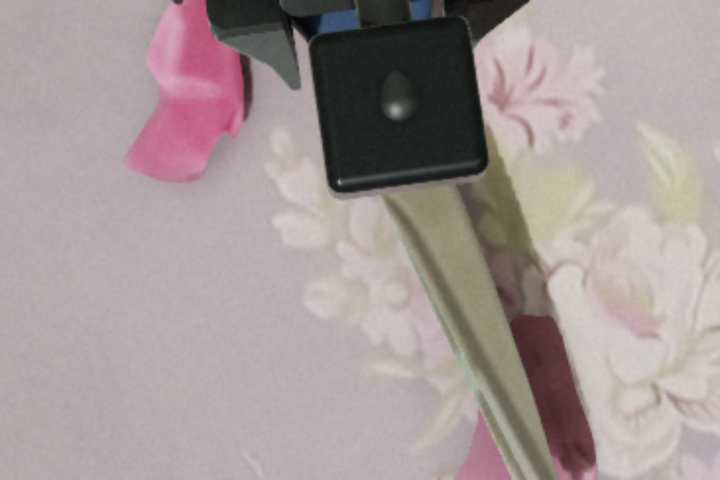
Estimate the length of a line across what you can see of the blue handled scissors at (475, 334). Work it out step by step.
Real size ≈ 1.8 cm
Opposite edges: (450, 346), (507, 319)
Apparent size = sqrt((507 - 450)^2 + (346 - 319)^2) = 63 px
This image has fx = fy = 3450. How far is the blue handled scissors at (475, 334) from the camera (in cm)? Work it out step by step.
Distance from the camera = focal length * real size / apparent size = 3450 * 1.8 / 63 = 98.6 cm
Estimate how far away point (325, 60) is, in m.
0.88
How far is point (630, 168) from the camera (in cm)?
104.9
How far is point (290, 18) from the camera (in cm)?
100.9
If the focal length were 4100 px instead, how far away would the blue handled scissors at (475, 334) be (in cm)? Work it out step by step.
Distance from the camera = focal length * real size / apparent size = 4100 * 1.8 / 63 = 117.1 cm
